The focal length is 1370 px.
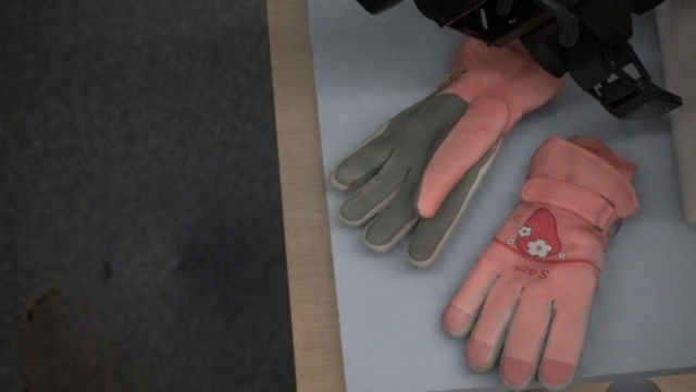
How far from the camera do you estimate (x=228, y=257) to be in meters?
1.746

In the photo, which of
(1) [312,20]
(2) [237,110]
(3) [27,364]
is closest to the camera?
(1) [312,20]

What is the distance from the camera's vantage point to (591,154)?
105.4 cm

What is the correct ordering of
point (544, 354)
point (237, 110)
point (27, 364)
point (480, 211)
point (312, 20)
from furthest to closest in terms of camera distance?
point (237, 110) > point (27, 364) > point (312, 20) > point (480, 211) > point (544, 354)

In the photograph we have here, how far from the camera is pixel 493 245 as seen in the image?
1041 millimetres

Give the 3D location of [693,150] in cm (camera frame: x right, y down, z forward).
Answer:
(26.2, -3.4, 103.8)

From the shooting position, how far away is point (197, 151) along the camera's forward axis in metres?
1.807

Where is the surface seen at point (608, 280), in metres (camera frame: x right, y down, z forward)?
(0.201, 0.065, 1.056)

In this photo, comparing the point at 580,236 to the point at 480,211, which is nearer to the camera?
the point at 580,236

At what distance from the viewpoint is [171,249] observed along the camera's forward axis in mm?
1752

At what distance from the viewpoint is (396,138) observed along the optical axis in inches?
42.51

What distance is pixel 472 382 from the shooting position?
3.363 ft

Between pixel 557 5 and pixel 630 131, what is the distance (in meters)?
0.236

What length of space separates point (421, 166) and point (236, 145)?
0.773 m

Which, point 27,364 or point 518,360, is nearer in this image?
point 518,360

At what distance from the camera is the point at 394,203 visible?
3.471 ft

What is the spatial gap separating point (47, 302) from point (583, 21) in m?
0.961

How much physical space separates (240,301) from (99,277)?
184 millimetres

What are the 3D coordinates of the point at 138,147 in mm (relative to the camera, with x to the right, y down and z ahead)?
(-278, -64, 1811)

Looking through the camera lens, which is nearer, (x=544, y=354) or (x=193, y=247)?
(x=544, y=354)

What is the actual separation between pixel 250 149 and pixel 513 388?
2.861 feet

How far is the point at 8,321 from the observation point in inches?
67.65

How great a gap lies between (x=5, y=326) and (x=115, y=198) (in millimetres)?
214
